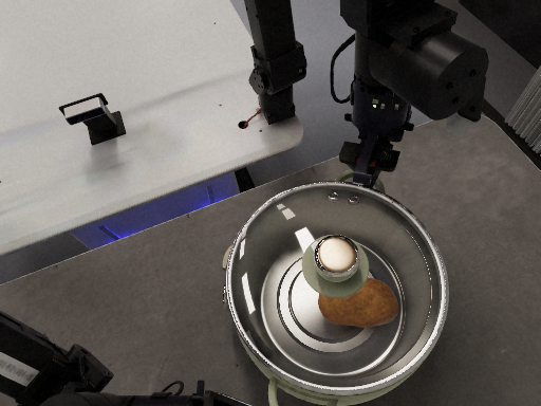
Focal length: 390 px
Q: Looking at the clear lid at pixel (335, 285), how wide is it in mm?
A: The breadth of the clear lid at pixel (335, 285) is about 235 mm.
